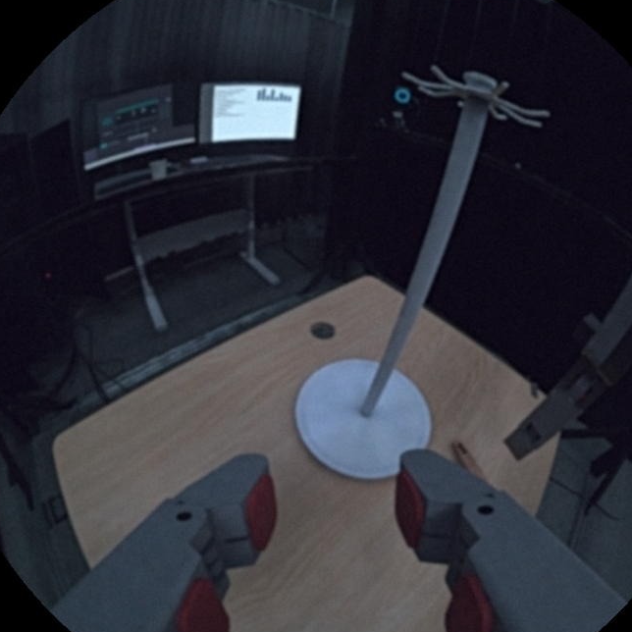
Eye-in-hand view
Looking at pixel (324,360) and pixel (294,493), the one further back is pixel (324,360).
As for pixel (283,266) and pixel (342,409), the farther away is pixel (283,266).
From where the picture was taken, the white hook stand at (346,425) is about 365 millimetres away.
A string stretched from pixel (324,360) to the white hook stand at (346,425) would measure 135 millimetres.
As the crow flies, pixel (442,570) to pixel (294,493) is 221 millimetres.
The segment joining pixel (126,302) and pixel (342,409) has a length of 1682 millimetres.
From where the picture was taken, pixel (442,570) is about 207 millimetres away.
